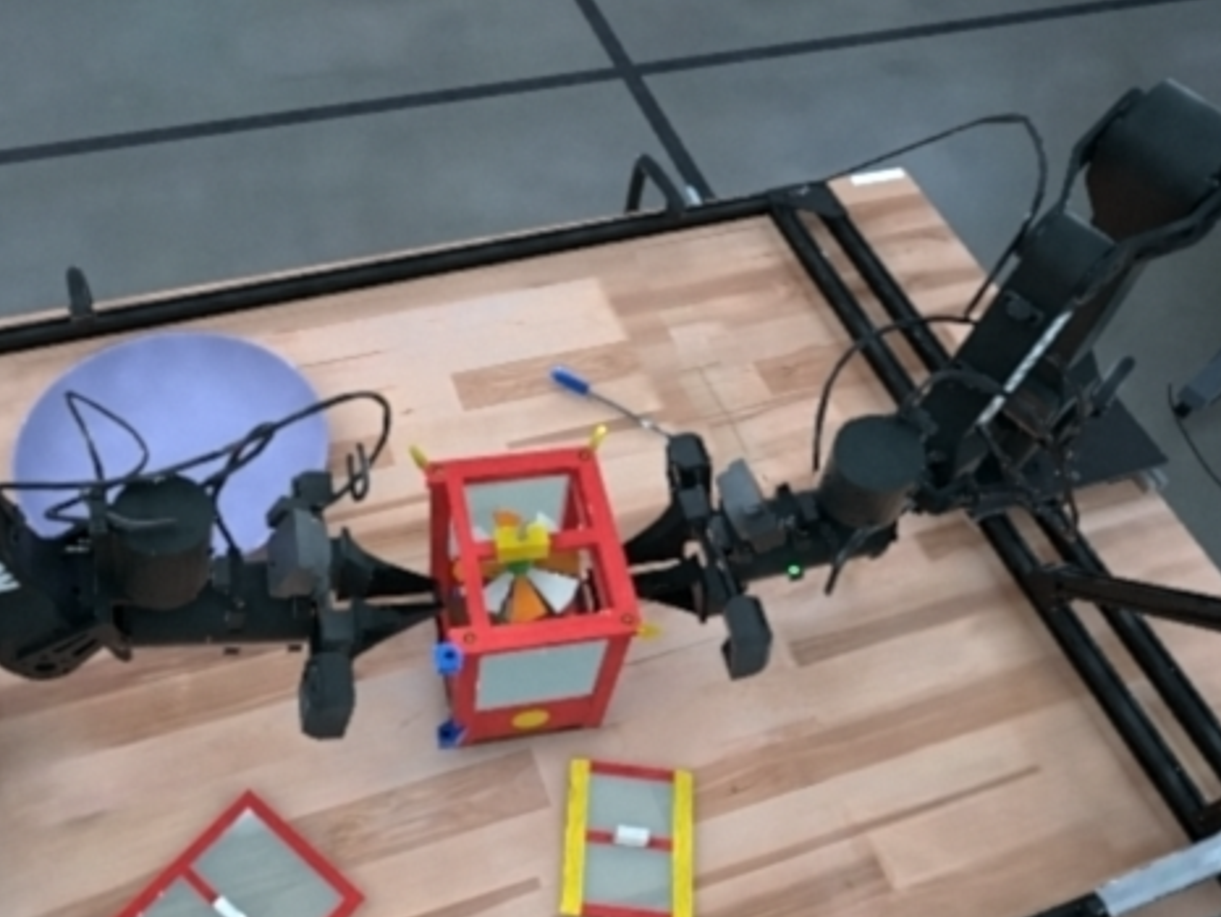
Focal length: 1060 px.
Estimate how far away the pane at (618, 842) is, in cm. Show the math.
Actual span ≈ 9.0 cm
Edges: (566, 839), (691, 848)
Apparent span = √((691 - 566)² + (848 - 839)²) = 125 px
Depth = focal length × actual span / apparent span = 1060 × 9.0 / 125 = 76.3 cm
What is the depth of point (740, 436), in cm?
98.4
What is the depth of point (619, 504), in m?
0.930
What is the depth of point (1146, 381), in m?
2.116
